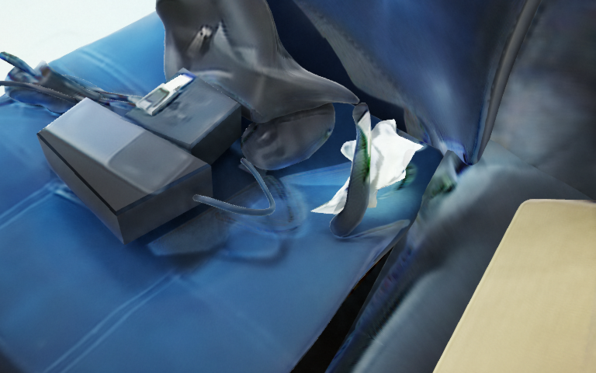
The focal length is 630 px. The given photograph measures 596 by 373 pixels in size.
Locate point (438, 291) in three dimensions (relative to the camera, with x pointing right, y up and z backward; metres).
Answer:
(0.131, -0.098, -0.588)

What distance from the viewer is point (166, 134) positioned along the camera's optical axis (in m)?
0.56

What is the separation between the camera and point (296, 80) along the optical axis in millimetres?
579

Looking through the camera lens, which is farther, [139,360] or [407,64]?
[407,64]

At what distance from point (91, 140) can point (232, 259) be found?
16.1 centimetres

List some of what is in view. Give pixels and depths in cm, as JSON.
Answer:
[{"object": "dark grey box", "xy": [188, 115], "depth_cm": 58.0}]

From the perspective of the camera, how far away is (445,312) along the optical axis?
0.57 metres

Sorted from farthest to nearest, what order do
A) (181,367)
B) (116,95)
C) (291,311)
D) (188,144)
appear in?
1. (116,95)
2. (188,144)
3. (291,311)
4. (181,367)

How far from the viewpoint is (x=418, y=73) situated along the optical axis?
65.2 cm

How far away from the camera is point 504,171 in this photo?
0.68m

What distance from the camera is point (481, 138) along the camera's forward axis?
0.64m

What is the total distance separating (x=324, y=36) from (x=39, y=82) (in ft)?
1.00

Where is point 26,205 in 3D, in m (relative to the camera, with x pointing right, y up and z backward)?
(-0.242, -0.017, -0.564)

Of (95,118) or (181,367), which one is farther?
(95,118)

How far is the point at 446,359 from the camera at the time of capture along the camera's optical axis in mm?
460

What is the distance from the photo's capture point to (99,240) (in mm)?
568

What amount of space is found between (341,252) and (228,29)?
25.1 centimetres

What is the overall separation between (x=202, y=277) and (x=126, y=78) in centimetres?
25.4
